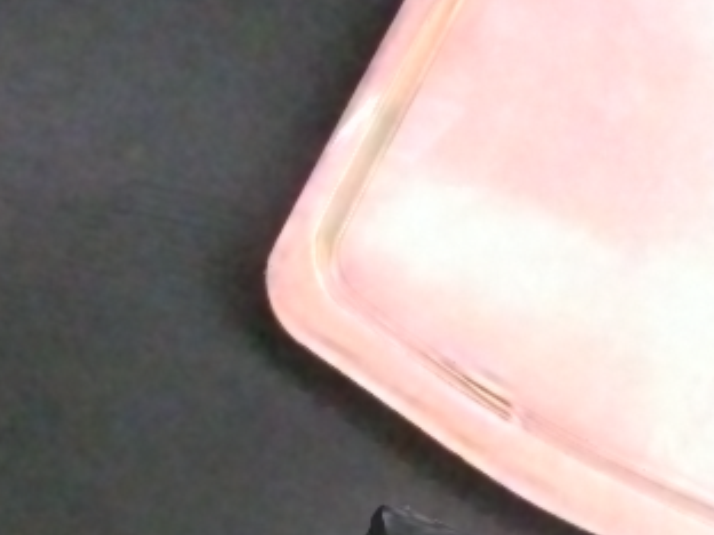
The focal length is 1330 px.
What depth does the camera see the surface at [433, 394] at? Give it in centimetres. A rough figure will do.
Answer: 30 centimetres
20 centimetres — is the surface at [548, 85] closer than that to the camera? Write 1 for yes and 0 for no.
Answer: 0
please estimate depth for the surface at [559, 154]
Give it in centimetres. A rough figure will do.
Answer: 33 centimetres
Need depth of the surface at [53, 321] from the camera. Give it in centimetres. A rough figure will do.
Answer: 30 centimetres
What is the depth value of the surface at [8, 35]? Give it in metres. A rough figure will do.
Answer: 0.31 metres
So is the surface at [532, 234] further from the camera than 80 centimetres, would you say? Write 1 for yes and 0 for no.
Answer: 0
